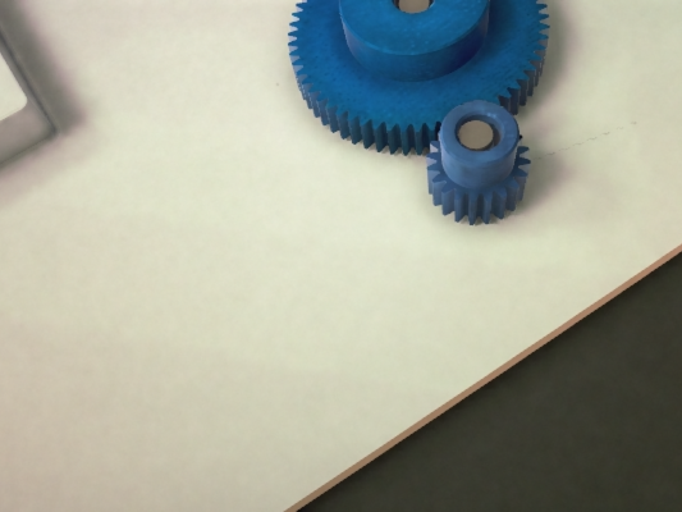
Between point [60, 233] and the blue toothed cylinder at [486, 173], the greater distance from the camera belongs to point [60, 233].
When point [252, 33] and point [461, 252] are compared by camera distance, the farther is point [252, 33].
As far as I can tell, point [527, 200] is 17.2 cm from the camera.
In the comparison between point [248, 380] and point [324, 129], the closer to the camera is point [248, 380].
